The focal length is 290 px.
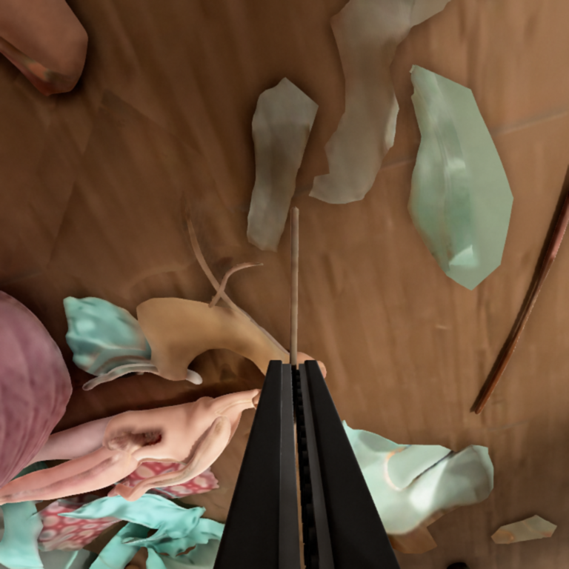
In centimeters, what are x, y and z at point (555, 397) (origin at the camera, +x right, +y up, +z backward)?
(17.4, -7.3, -18.5)

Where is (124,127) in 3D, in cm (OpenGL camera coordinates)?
(-7.0, 6.9, -12.5)

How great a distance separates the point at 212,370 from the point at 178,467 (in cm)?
7.9

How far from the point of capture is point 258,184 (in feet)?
0.42

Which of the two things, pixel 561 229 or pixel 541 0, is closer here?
pixel 541 0

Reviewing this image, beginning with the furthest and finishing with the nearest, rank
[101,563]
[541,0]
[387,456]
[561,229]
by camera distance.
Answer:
[101,563], [387,456], [561,229], [541,0]

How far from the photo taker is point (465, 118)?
0.12 m

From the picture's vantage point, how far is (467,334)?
166 millimetres

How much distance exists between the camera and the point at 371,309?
16.0cm

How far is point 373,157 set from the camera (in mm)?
130

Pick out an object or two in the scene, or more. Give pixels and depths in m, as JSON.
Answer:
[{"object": "thin reddish-brown stick", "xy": [550, 251], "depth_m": 0.144}, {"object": "pale green scrap", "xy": [456, 177], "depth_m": 0.127}, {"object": "sheer scrap", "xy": [359, 27], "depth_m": 0.111}]

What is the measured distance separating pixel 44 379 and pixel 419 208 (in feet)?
0.66

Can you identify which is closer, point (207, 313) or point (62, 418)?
point (207, 313)

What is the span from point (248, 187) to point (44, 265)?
11.4 cm

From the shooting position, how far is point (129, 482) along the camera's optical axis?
18.8 centimetres

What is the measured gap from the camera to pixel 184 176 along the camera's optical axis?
0.13 m

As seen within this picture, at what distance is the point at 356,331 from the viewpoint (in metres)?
0.17

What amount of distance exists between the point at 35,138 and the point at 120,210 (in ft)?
0.14
